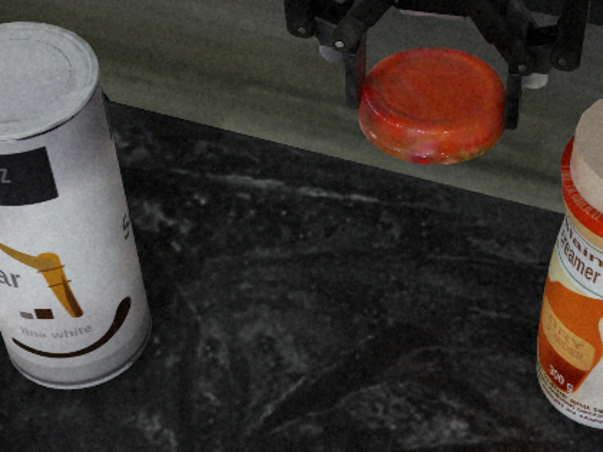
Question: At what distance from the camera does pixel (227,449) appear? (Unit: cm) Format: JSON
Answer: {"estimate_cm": 63.4}

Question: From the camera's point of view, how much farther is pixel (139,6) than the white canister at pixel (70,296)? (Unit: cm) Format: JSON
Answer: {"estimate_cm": 188.9}

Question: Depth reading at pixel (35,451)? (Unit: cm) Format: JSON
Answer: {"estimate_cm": 64.0}

